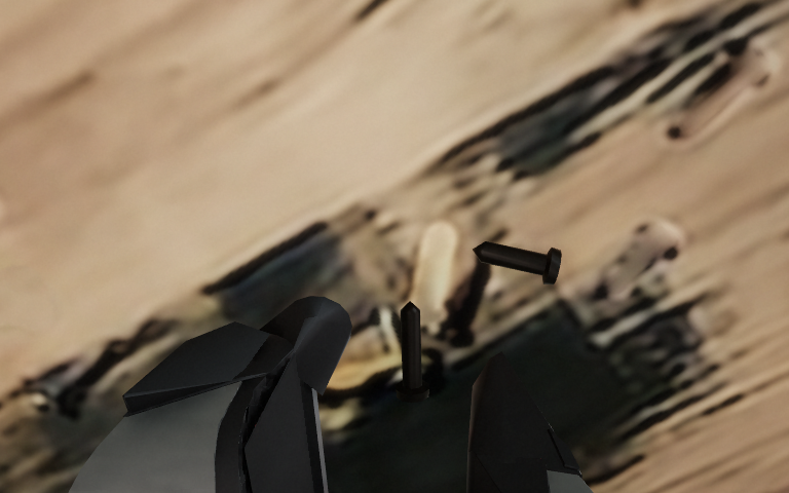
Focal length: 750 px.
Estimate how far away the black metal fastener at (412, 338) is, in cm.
13.6
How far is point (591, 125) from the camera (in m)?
0.124
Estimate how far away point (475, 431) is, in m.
0.110
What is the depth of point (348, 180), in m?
0.128
